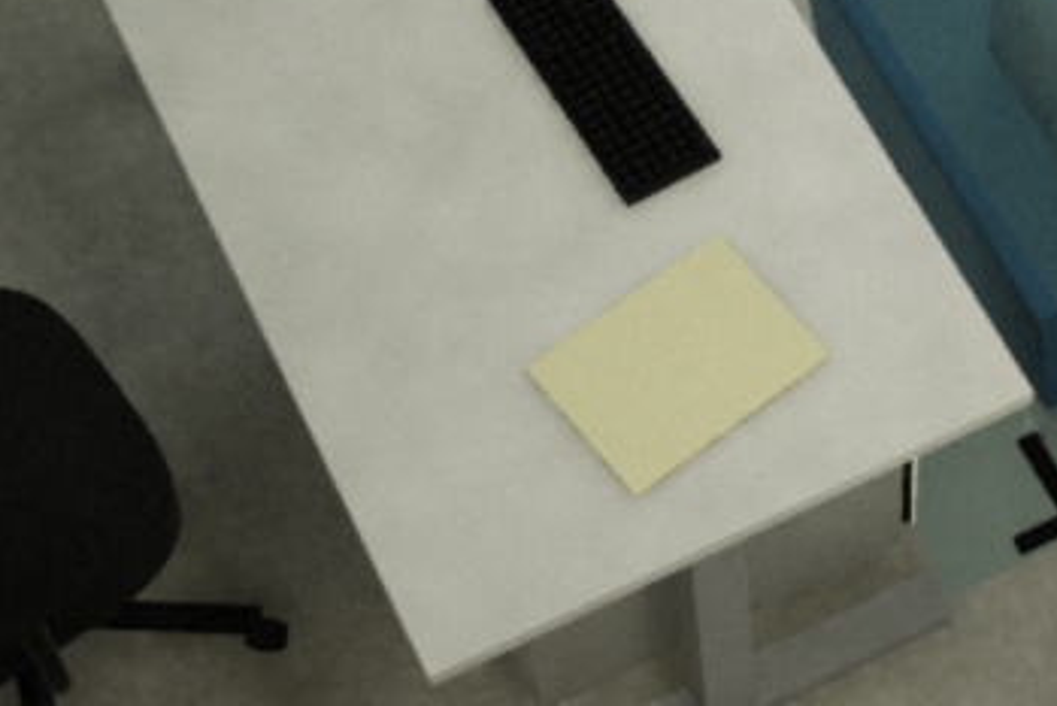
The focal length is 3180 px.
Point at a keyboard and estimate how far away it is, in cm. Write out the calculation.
Position in the image: (558, 28)
Edges: (558, 105), (647, 45)
Span in the image = √((647 − 558)² + (105 − 45)²) = 107 px
Physical span ≈ 13.4 cm
Distance from the camera = focal length × physical span ÷ span in the image = 3180 × 13.4 ÷ 107 = 398.2 cm
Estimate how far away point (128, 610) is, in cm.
412.3
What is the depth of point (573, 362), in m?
3.636
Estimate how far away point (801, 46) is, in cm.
388.5
